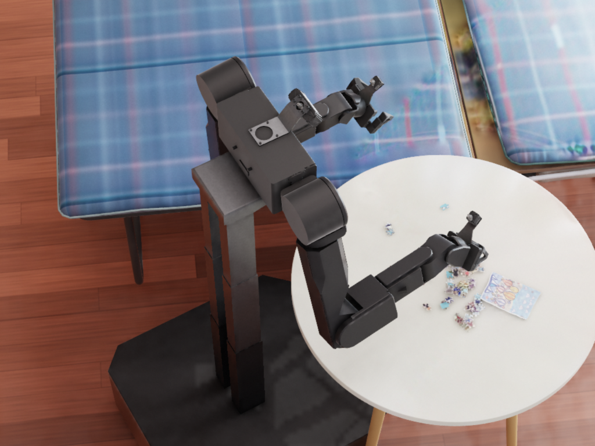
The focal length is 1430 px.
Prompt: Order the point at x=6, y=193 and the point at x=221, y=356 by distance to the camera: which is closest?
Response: the point at x=221, y=356

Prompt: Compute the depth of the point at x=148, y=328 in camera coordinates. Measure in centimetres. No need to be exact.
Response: 447 cm

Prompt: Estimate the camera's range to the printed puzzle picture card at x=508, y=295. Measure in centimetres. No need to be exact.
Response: 364 cm

